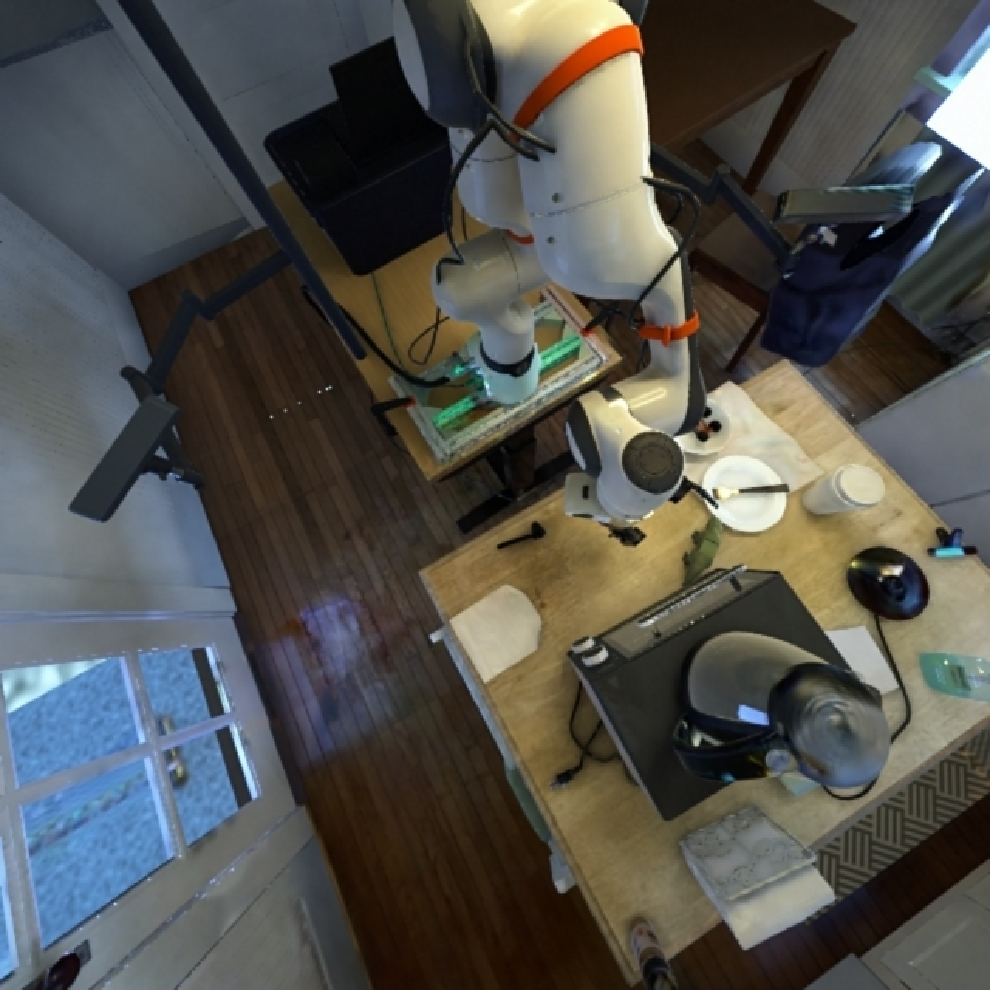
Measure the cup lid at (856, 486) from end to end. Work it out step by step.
Real span ≈ 8.5 cm
Endpoints: (856, 465), (856, 510)
Span in the image = 510 − 465 = 45 px
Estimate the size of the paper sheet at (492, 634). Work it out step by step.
Real span ≈ 16.6 cm
Endpoints: (467, 651), (534, 608)
Span in the image = √((534 − 467)² + (651 − 608)²) = 80 px
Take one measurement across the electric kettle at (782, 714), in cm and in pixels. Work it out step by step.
Real span ≈ 14.4 cm
Endpoints: (779, 774), (787, 643)
Span in the image = √((787 − 779)² + (774 − 643)²) = 131 px
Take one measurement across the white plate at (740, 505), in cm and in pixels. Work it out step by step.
Real span ≈ 14.9 cm
Endpoints: (713, 513), (783, 511)
Span in the image = √((783 − 713)² + (513 − 511)²) = 70 px
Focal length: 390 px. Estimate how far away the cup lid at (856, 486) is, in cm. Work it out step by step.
Depth = focal length × real span ÷ span in the image = 390 × 8.5 ÷ 45 = 73.7 cm
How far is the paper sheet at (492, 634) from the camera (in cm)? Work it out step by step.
Depth = focal length × real span ÷ span in the image = 390 × 16.6 ÷ 80 = 80.9 cm
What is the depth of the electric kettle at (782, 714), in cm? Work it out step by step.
Depth = focal length × real span ÷ span in the image = 390 × 14.4 ÷ 131 = 42.9 cm
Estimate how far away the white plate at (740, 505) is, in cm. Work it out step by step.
Depth = focal length × real span ÷ span in the image = 390 × 14.9 ÷ 70 = 83.0 cm
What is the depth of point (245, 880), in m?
1.167
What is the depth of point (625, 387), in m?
0.492
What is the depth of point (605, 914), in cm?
67.5
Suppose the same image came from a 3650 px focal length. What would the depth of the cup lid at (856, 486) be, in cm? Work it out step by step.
Depth = focal length × real span ÷ span in the image = 3650 × 8.5 ÷ 45 = 689.4 cm
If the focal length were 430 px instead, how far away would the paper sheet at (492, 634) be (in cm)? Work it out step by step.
Depth = focal length × real span ÷ span in the image = 430 × 16.6 ÷ 80 = 89.2 cm
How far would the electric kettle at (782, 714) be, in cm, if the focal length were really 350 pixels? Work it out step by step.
Depth = focal length × real span ÷ span in the image = 350 × 14.4 ÷ 131 = 38.5 cm
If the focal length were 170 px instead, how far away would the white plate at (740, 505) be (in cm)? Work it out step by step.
Depth = focal length × real span ÷ span in the image = 170 × 14.9 ÷ 70 = 36.2 cm
